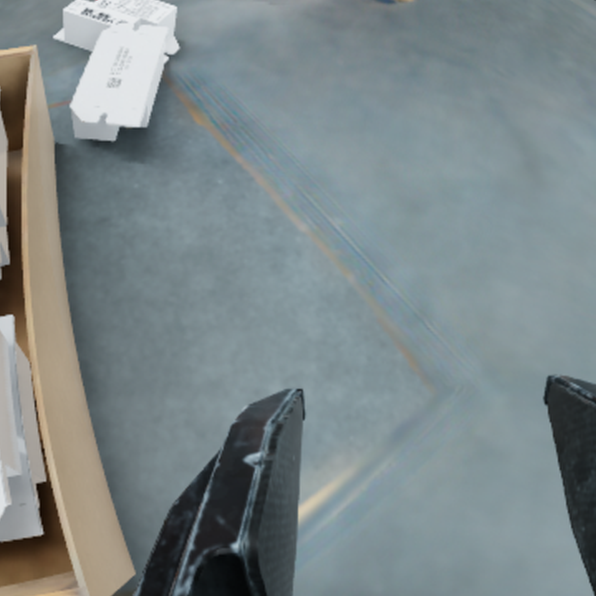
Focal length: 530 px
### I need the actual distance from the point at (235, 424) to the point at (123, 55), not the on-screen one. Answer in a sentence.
Measured point to point, the point at (235, 424) and the point at (123, 55) are 0.262 metres apart.

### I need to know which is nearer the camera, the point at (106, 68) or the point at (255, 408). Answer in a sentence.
Between the point at (106, 68) and the point at (255, 408), the lens is nearest to the point at (255, 408).

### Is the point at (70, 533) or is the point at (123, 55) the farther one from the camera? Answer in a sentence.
As for the point at (70, 533) and the point at (123, 55), the farther away is the point at (123, 55).

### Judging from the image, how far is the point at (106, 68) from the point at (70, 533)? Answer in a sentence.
distance from the point at (106, 68) to the point at (70, 533) is roughly 0.233 metres

